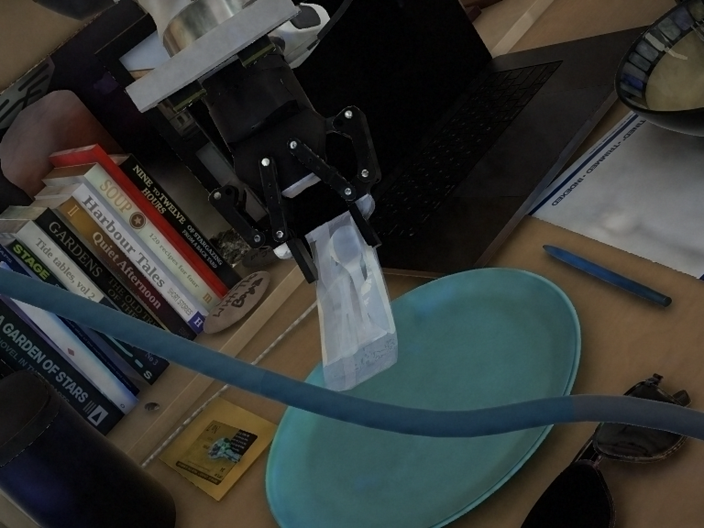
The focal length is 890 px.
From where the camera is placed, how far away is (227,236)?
1036 millimetres

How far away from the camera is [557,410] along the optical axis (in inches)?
5.41

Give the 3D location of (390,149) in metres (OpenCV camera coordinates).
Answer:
(0.043, -0.129, 1.002)

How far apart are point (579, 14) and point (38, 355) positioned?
72.2cm

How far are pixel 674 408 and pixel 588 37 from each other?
93.0 cm

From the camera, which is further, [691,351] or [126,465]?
[126,465]

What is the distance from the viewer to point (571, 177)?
78.8 cm

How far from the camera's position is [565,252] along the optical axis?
69.5cm

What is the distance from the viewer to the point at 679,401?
0.520 meters

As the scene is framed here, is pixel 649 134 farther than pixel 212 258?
No

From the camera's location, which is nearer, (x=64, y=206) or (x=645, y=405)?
(x=645, y=405)

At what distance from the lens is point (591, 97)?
849mm

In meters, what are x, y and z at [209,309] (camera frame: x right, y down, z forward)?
(-0.155, 0.049, 0.967)

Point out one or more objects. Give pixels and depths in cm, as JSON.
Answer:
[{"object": "book", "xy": [123, 265], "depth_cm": 90.5}, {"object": "white wrapper", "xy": [356, 280], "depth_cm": 65.3}]

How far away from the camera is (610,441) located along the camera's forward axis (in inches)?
19.91

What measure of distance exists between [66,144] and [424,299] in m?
0.491

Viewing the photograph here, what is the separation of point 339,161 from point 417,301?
260 mm

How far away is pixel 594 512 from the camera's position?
48.6 centimetres
